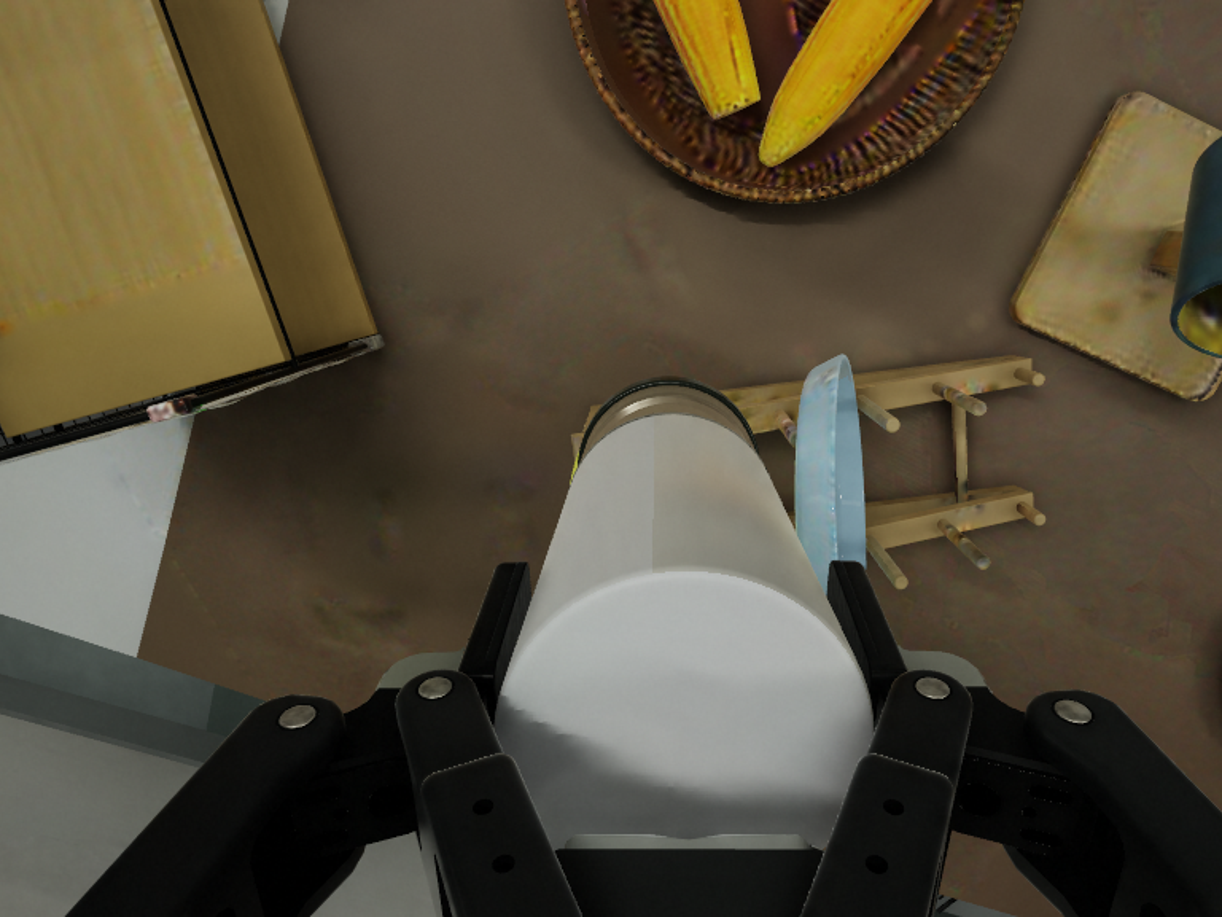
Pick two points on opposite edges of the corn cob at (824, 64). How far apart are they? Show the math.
True span: about 4.4 cm
Opposite edges: (801, 47), (860, 91)
Apparent span = sqrt((860 - 801)^2 + (91 - 47)^2) = 74 px
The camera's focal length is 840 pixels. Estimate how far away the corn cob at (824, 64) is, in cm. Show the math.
Depth = focal length * true span / apparent span = 840 * 4.4 / 74 = 49.9 cm
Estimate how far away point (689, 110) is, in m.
0.55
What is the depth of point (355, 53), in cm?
54.4
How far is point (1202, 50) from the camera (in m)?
0.56
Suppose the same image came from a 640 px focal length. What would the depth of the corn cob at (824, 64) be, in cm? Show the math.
Depth = focal length * true span / apparent span = 640 * 4.4 / 74 = 38.1 cm
